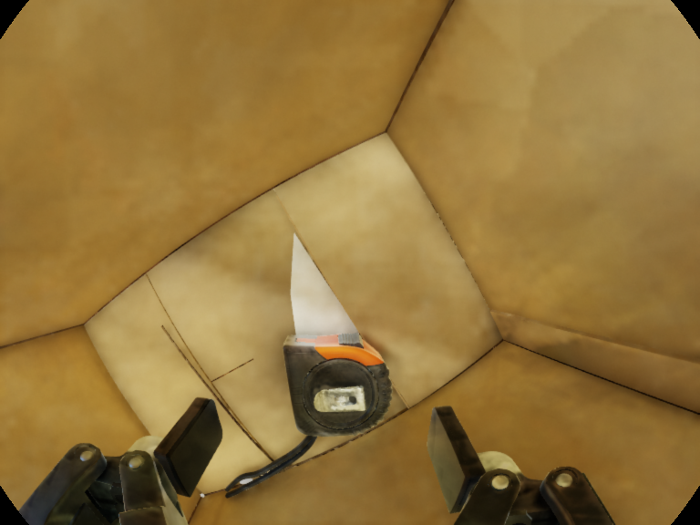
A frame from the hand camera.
Query: Would moving the gripper 60 millimetres in its pointing direction leave it still before the spot at pixel 390,119? (Y/N)
Result: Y
Query: Self-check: in my camera frame, up or down to aim at the spot at pixel 529,184?
Result: up
Query: how far in front of the tool tip is the black measuring tape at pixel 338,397, along the approach
Result: 55 millimetres
Query: Tell me the gap between the fingertips and the spot at pixel 323,239.
Result: 121 millimetres
Query: The spot at pixel 529,184 left of the gripper? (Y/N)
Result: N
Query: Give me the in-plane correction for aiming the gripper at the spot at pixel 390,119.
Result: right 40 millimetres / up 150 millimetres
Query: In which direction and by how much should the end effector translate sideways to align with the black measuring tape?
Result: right 4 millimetres
